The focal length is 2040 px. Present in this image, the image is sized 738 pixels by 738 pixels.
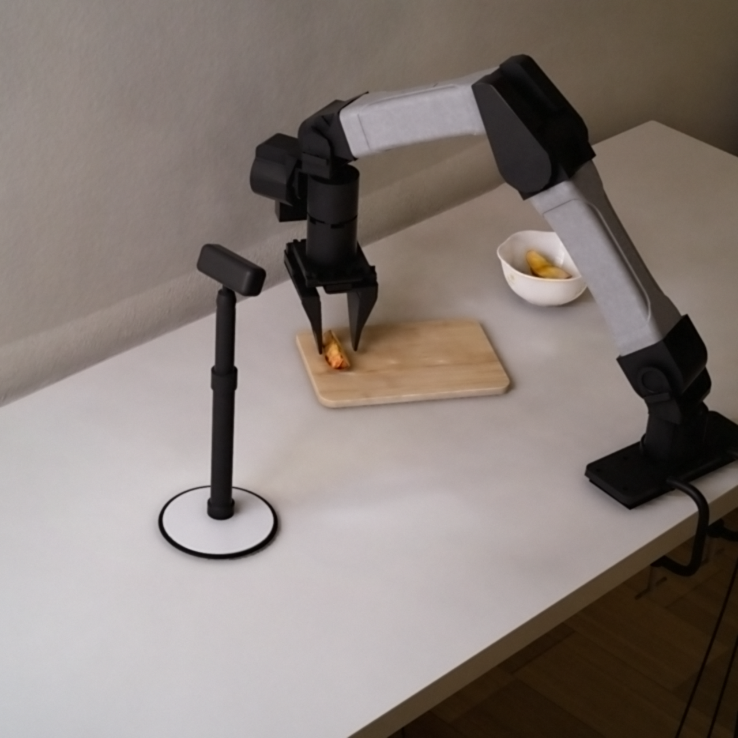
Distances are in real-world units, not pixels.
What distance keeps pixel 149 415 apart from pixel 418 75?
58.7 centimetres

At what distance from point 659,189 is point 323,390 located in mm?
710

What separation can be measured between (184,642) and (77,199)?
53.4 cm

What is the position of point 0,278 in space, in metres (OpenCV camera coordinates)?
(-0.389, -0.095, 2.154)

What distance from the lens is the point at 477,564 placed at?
2044 mm

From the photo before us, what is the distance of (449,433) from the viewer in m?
2.24

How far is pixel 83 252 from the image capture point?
222.7 cm

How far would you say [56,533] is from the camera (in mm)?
2045

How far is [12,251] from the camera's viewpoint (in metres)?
2.15

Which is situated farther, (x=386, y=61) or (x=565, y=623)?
(x=565, y=623)

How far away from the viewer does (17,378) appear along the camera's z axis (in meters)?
2.23

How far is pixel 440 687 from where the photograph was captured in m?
1.91

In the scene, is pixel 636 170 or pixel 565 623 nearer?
pixel 636 170

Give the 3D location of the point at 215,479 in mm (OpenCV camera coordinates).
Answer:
(-153, 111, 2044)

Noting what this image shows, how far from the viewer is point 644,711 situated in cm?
296.9

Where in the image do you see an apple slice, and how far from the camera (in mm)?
(545, 268), 2479 mm

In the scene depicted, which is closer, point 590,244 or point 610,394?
point 590,244

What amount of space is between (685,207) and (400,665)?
1.03 meters
